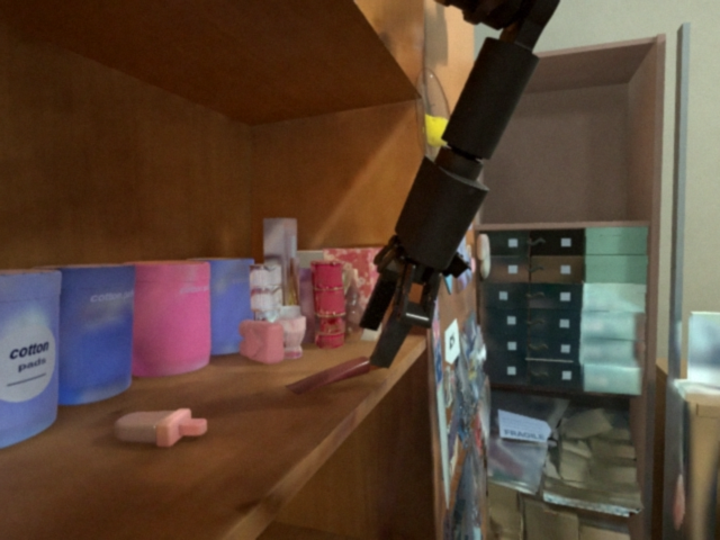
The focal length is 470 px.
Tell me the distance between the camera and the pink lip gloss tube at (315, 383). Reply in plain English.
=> About 46.4 cm.
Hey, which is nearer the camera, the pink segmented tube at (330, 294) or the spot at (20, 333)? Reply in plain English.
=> The spot at (20, 333) is in front.
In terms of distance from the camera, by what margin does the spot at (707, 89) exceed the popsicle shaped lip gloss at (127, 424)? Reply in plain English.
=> 137.2 cm farther.
